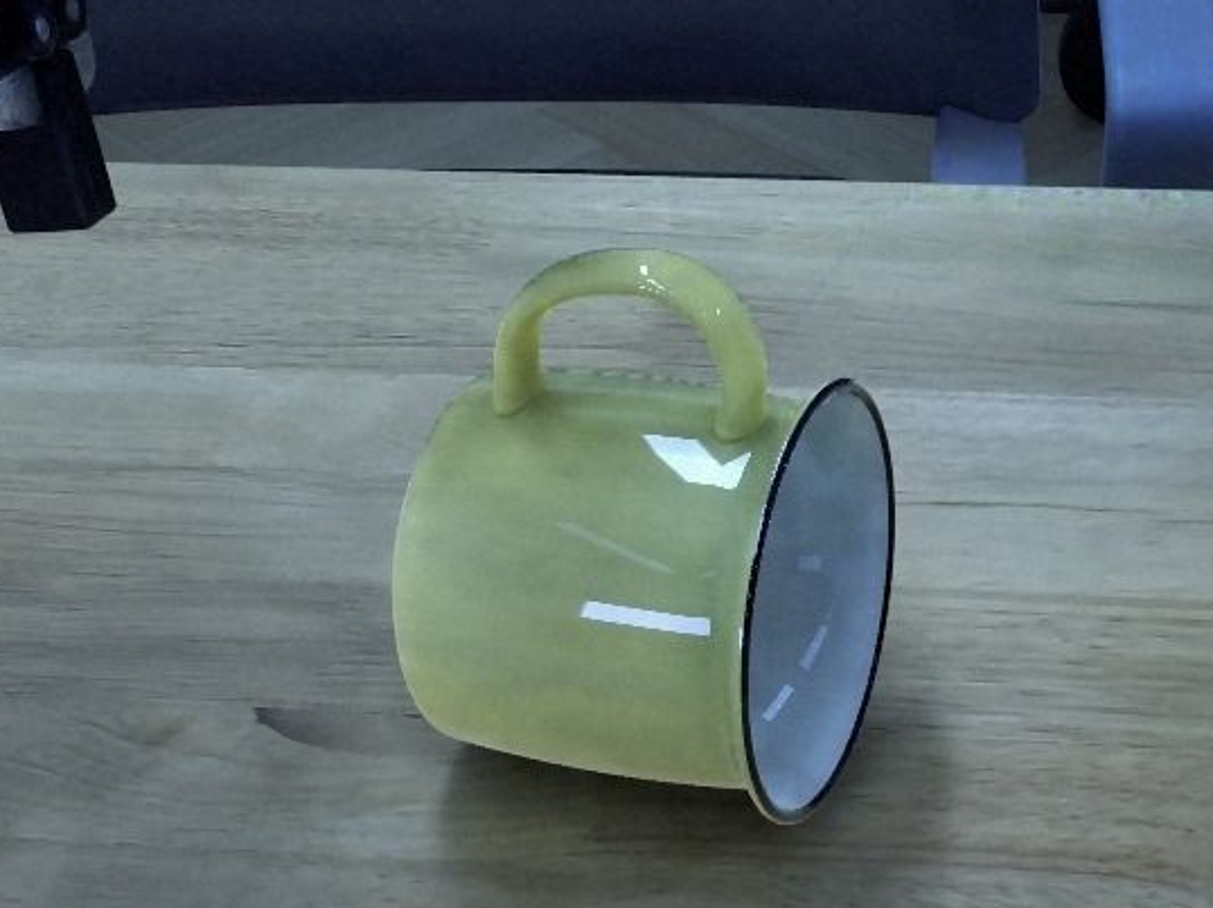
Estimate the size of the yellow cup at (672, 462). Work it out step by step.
Actual size ≈ 11.0 cm
Endpoints: (592, 770), (721, 277)
Apparent size = √((721 - 592)² + (770 - 277)²) = 510 px
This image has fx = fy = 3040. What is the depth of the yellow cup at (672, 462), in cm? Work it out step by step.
Distance = focal length · actual size / apparent size = 3040 · 11.0 / 510 = 65.6 cm
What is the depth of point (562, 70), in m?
1.426
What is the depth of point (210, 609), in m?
0.741
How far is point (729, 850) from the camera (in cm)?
66.1
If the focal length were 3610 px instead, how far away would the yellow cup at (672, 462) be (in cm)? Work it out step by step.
Distance = focal length · actual size / apparent size = 3610 · 11.0 / 510 = 77.9 cm
